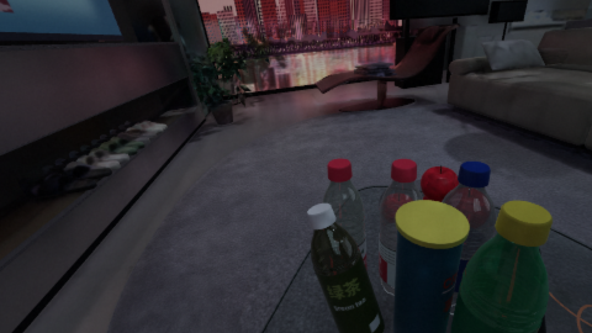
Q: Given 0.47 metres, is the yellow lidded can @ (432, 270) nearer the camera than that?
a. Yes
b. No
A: a
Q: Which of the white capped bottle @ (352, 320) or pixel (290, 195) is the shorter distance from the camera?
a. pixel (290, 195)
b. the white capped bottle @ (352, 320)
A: b
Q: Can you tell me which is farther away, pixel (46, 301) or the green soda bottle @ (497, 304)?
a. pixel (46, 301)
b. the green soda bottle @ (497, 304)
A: a
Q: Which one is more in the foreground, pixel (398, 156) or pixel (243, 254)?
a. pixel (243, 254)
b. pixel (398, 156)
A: a
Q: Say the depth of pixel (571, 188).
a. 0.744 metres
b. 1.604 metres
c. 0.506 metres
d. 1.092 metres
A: d
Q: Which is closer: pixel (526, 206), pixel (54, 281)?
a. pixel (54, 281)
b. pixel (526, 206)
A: b
